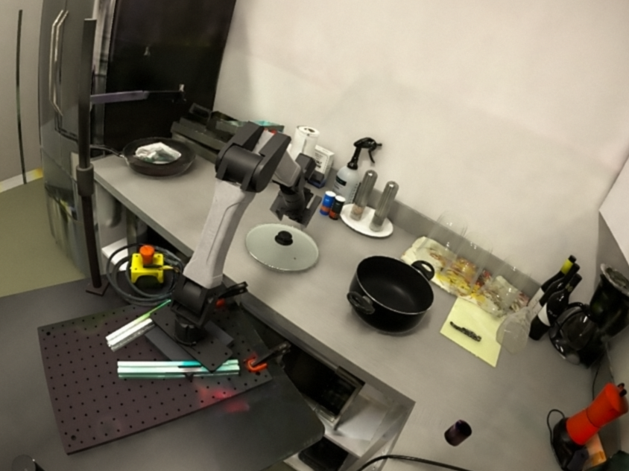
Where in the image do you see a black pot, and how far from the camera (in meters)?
(376, 284), 1.144 meters

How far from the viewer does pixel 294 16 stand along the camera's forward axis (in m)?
1.421

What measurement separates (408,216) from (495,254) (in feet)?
1.306

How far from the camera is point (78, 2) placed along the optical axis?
3.465ft

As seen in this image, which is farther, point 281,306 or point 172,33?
point 172,33

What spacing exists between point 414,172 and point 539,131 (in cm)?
52.5

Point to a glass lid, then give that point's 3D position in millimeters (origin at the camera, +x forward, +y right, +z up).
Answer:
(280, 257), at (1099, -102, -65)

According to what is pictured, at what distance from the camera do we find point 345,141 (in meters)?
1.529

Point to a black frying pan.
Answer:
(181,167)

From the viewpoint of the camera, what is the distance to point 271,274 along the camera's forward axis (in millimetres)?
1059

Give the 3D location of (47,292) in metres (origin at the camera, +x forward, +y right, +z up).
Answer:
(0.722, -0.656, -0.132)

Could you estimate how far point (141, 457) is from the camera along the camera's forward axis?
1.694ft

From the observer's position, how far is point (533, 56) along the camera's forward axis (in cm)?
100.9

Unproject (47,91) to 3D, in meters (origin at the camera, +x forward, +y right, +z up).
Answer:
(1.421, -1.367, 0.749)

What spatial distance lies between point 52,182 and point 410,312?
1980 mm

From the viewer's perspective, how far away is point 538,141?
1112 mm

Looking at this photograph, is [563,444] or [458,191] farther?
[458,191]

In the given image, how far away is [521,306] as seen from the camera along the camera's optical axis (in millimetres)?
1265

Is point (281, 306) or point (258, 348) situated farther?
point (281, 306)

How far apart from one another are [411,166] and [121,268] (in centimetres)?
130.5
